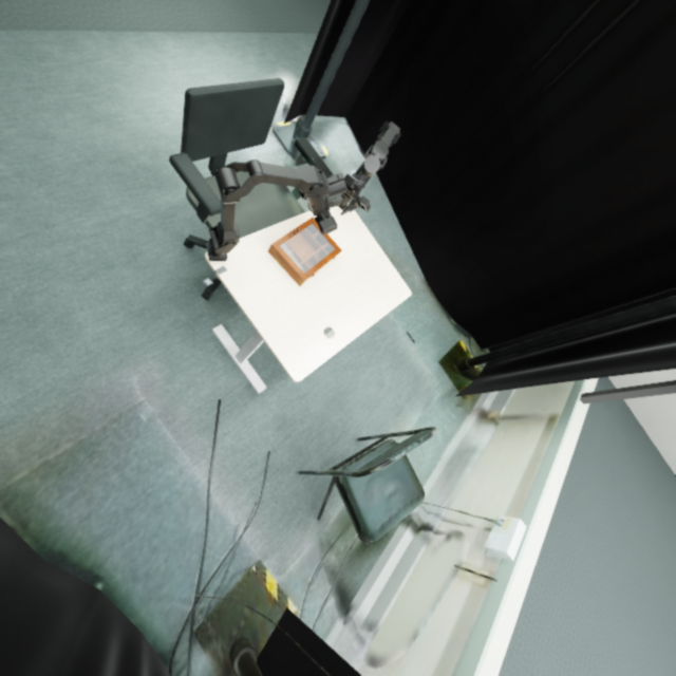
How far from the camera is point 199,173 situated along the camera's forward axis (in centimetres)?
122.8

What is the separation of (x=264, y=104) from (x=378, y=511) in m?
1.813

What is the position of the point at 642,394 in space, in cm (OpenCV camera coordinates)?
(166.7, 30.9, 179.9)

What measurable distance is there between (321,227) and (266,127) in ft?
2.359

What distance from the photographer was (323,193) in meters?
1.034

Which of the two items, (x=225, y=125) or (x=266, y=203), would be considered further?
(x=266, y=203)

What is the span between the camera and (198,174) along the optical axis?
1.224 meters

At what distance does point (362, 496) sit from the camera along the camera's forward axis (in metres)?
1.455

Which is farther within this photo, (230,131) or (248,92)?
(230,131)

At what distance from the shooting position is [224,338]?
1.819 metres

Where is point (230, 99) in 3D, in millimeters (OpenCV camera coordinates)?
(-400, -890, 1228)

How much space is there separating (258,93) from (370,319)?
1.009 m

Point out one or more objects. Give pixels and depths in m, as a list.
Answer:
- folding chair (381, 483): 1.520 m
- brown wooden compartment box (294, 255): 1.342 m
- office chair (211, 110): 1.214 m

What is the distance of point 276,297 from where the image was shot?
1308 mm

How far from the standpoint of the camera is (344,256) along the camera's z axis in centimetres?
154.0

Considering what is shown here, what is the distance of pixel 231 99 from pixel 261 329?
865 mm

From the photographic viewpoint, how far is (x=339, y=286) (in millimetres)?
1471

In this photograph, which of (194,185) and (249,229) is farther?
(249,229)
